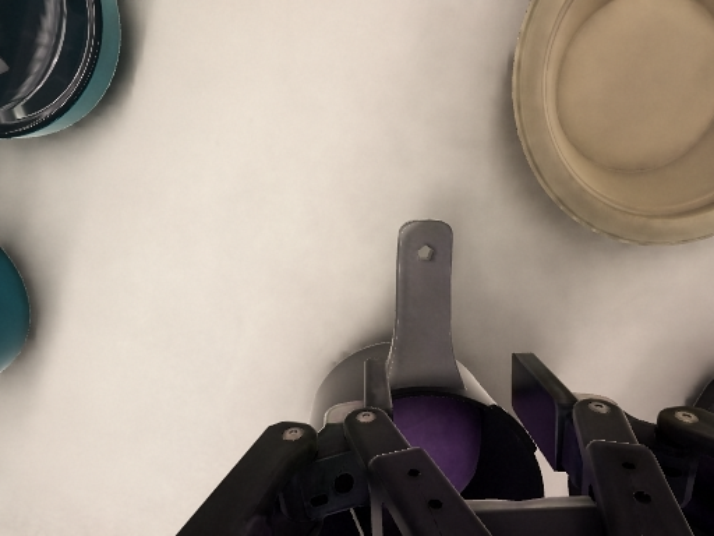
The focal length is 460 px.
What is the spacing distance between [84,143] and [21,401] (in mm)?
161

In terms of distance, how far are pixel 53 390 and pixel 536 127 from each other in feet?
0.999

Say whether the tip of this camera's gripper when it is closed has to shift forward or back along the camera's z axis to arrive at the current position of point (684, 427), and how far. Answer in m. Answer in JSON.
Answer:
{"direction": "back", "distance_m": 0.058}

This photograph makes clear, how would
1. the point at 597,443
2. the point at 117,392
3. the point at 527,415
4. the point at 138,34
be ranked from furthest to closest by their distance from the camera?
the point at 117,392
the point at 138,34
the point at 527,415
the point at 597,443

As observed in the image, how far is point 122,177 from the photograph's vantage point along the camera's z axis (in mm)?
249

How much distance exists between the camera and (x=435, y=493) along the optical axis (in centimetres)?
8.3

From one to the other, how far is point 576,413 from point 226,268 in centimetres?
19.8

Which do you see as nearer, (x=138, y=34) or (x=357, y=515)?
(x=357, y=515)

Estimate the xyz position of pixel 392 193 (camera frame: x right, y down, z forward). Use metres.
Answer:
(0.020, -0.041, 0.254)

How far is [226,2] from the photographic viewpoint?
0.230m

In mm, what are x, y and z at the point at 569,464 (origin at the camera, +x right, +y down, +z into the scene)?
(57, 52, 124)

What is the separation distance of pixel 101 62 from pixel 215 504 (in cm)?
20.6

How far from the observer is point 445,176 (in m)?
0.253

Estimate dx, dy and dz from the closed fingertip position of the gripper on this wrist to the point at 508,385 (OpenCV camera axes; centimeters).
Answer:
(6.1, 3.3, 11.8)

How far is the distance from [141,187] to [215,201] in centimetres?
4.0

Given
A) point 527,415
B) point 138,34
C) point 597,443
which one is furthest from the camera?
point 138,34

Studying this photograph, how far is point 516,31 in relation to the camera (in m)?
0.236

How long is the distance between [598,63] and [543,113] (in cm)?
6.1

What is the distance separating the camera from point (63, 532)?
0.302 metres

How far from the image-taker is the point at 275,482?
96 millimetres

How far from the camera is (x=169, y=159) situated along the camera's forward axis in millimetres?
248

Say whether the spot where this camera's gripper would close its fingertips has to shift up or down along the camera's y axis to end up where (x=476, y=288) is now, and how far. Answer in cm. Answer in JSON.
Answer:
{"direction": "up", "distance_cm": 2.7}

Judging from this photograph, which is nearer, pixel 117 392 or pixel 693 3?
pixel 693 3

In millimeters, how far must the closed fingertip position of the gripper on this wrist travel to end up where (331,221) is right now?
121

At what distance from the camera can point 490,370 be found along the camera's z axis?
281mm

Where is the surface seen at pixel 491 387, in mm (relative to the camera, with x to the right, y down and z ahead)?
(82, 73, 284)

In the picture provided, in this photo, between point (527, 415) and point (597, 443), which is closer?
point (597, 443)
